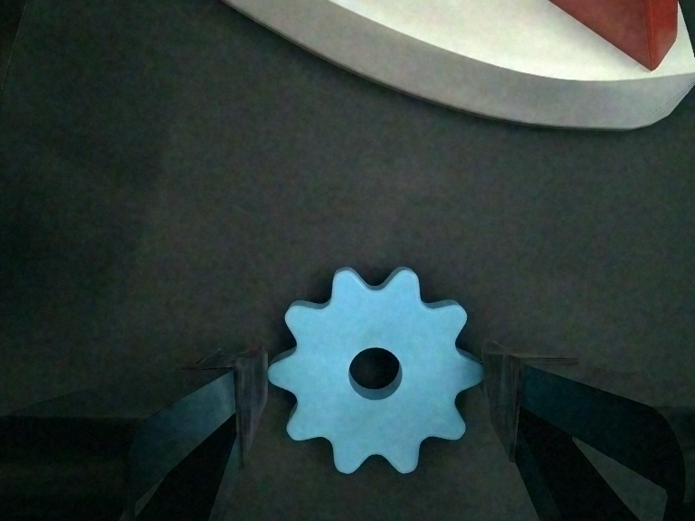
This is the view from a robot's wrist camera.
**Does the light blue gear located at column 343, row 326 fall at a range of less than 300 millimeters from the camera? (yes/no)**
yes

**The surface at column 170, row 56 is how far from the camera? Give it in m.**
It's about 0.153 meters away.

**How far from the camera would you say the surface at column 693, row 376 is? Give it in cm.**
I'd say 15.9 centimeters.

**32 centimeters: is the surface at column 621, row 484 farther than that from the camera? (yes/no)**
no

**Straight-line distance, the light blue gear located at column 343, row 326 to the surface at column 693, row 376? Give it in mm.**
About 98 millimeters apart.

